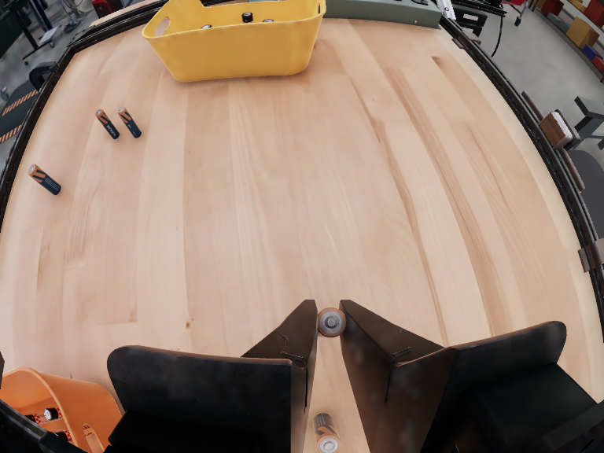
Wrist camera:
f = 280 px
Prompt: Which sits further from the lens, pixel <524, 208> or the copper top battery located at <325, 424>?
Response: Pixel <524, 208>, I'd say.

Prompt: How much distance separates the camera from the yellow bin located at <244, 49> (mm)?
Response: Roughly 247 millimeters from the viewpoint.

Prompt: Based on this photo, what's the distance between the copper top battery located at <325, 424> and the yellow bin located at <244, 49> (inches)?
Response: The distance is about 13.0 inches.

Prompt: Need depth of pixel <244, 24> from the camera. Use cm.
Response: 21.4 centimeters, roughly.

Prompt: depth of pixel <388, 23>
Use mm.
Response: Its depth is about 359 millimeters.

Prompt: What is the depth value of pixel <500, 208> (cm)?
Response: Its depth is about 23.0 centimeters.

